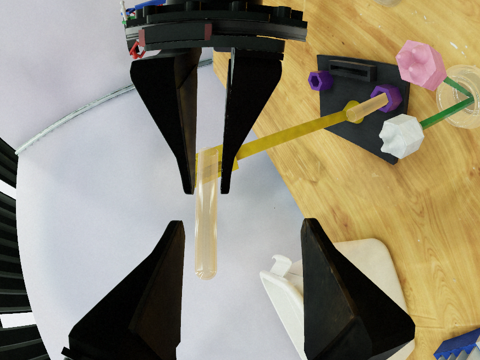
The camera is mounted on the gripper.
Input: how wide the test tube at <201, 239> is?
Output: From the image, the width of the test tube at <201, 239> is estimated at 1.2 centimetres.
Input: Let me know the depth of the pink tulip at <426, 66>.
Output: Along the camera's viewing axis, the pink tulip at <426, 66> is 5.1 centimetres out.
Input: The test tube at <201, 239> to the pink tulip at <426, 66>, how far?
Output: The distance separating the test tube at <201, 239> and the pink tulip at <426, 66> is roughly 13.3 centimetres.
